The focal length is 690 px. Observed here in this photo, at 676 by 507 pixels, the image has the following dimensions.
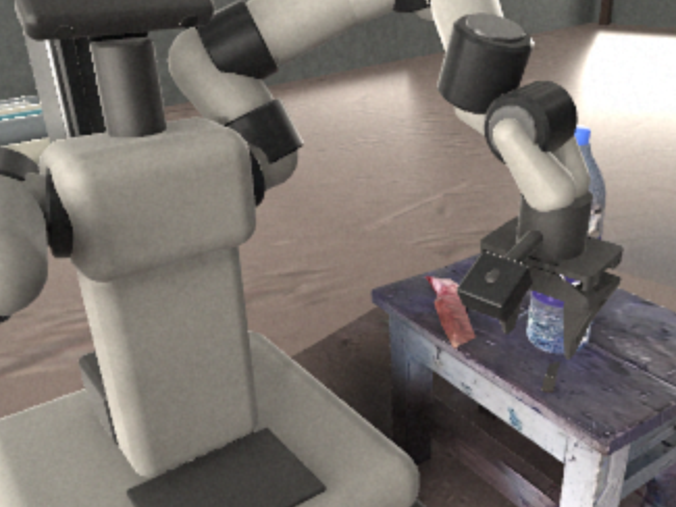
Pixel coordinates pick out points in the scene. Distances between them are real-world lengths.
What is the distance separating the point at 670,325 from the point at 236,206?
0.592 metres

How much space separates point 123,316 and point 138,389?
94mm

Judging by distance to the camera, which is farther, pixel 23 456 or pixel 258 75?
pixel 23 456

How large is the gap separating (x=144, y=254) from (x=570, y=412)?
487 millimetres

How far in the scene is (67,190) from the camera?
2.157ft

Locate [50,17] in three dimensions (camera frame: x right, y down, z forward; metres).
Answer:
(-0.249, -0.205, 0.629)

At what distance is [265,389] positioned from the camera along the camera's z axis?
103.7cm

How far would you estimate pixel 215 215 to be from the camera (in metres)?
0.738

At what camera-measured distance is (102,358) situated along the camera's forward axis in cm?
80.0

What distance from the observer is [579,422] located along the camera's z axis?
28.59 inches

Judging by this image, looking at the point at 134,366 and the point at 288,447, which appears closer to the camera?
the point at 134,366

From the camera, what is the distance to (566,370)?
0.819 meters

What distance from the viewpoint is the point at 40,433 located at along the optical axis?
0.969 metres

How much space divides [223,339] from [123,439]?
17.3 centimetres

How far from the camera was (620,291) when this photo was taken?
3.233ft

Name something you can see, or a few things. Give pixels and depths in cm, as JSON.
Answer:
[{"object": "reddish-pink scrap", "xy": [446, 308], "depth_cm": 92.6}, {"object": "stool", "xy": [670, 385], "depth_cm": 78.3}]

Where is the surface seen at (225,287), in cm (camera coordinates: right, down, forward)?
(-12.9, 4.1, 80.9)

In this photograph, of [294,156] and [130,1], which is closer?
[130,1]
